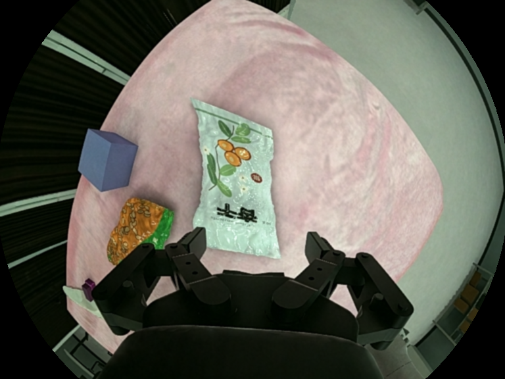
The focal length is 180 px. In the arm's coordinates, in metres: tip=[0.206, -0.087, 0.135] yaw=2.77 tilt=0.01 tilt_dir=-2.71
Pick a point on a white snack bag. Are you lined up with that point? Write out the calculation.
White snack bag: at (246, 185)
Going straight down, the gripper lands at: (257, 212)
Error right in the image ≈ -0.014 m
Error up in the image ≈ 0.036 m
Image right, in the arm's axes = (cos(yaw), sin(yaw)) = (cos(2.77), sin(2.77)) = (-0.932, 0.363)
Image up, in the arm's axes = (-sin(yaw), cos(yaw)) = (-0.363, -0.932)
Move = error right × image right + error up × image up = -0.014 × (-0.932, 0.363) + 0.036 × (-0.363, -0.932) = (0.000, -0.039) m
New position = tip + move = (0.206, -0.087) + (0.000, -0.039) = (0.206, -0.126) m
Distance to move = √(0.000² + (-0.039)²) = 0.039 m
Lined up (within 0.02 m)? 0.039 ≥ 0.02, so no
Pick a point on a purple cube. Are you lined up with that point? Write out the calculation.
Purple cube: at (102, 150)
Going straight down, the gripper lands at: (257, 212)
Error right in the image ≈ -0.227 m
Error up in the image ≈ 0.084 m
Image right, in the arm's axes = (cos(yaw), sin(yaw)) = (cos(2.77), sin(2.77)) = (-0.932, 0.363)
Image up, in the arm's axes = (-sin(yaw), cos(yaw)) = (-0.363, -0.932)
Move = error right × image right + error up × image up = -0.227 × (-0.932, 0.363) + 0.084 × (-0.363, -0.932) = (0.181, -0.161) m
New position = tip + move = (0.206, -0.087) + (0.181, -0.161) = (0.387, -0.248) m
Distance to move = √(0.181² + (-0.161)²) = 0.242 m
Lined up (within 0.02 m)? 0.242 ≥ 0.02, so no
